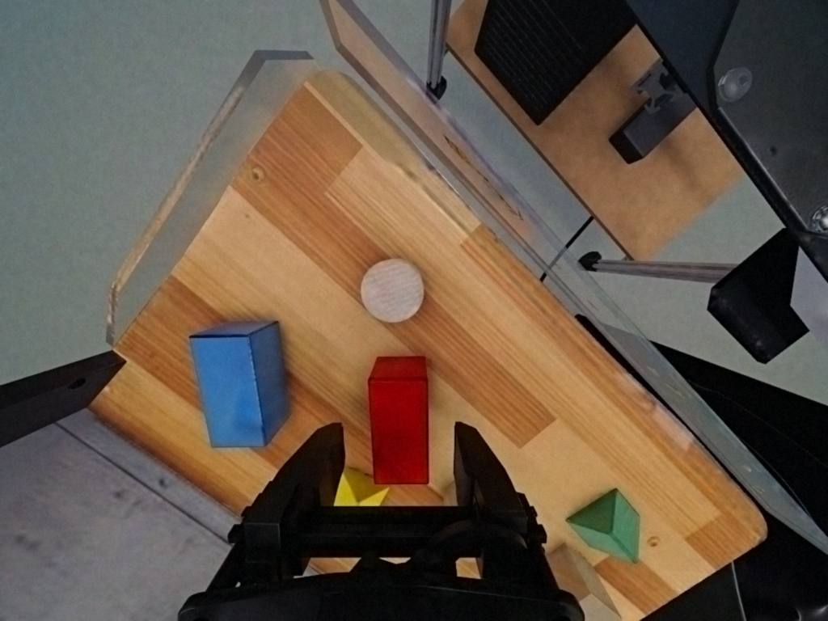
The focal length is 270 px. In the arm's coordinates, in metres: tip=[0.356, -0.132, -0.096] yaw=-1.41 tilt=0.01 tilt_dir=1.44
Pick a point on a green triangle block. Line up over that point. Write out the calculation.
Green triangle block: at (610, 517)
Where the gripper would land: (397, 436)
Offset right in the image ≈ 0.128 m
Offset up in the image ≈ -0.067 m
Image right, in the arm's axes = (cos(yaw), sin(yaw)) = (cos(-1.41), sin(-1.41)) = (0.160, -0.987)
Image up, in the arm's axes = (-sin(yaw), cos(yaw)) = (0.987, 0.160)
Move = offset right × image right + offset up × image up = 0.128 × (0.160, -0.987) + (-0.067) × (0.987, 0.160) = (-0.046, -0.137) m
Goal = tip + move = (0.356, -0.132) + (-0.046, -0.137) = (0.310, -0.269) m
Distance to move = √((-0.046)² + (-0.137)²) = 0.145 m
Lined up to begin with (within 0.02 m)? 0.145 ≥ 0.02, so no
